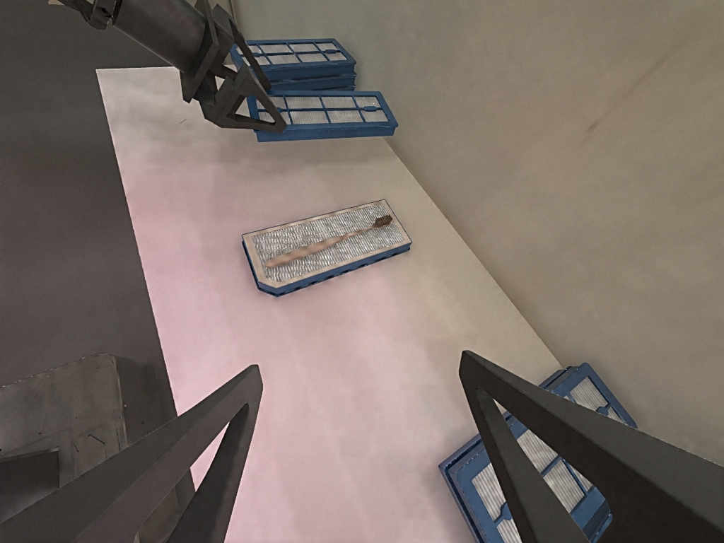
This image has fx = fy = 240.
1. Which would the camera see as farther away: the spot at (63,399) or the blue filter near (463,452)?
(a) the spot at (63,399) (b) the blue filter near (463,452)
a
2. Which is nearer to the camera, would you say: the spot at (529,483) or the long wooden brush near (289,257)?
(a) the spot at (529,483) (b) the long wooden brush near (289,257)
a
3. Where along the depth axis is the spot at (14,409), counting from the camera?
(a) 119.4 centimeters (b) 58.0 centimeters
b
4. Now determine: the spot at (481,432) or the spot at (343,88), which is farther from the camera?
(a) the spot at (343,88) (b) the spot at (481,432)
a
